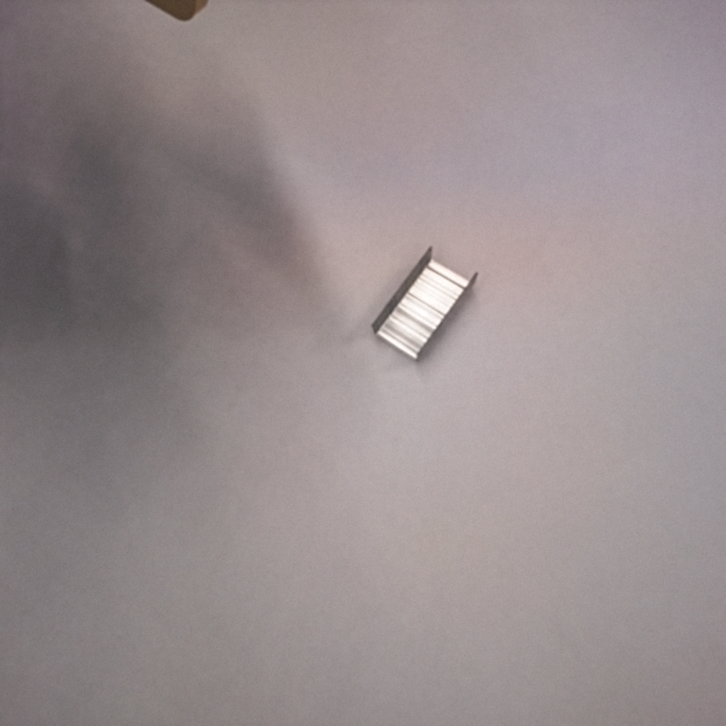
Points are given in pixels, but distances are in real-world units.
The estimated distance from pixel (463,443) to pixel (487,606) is 32 mm.
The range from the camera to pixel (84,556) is 91 mm.
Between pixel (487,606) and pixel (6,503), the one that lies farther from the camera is pixel (6,503).
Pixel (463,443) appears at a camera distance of 84 mm.
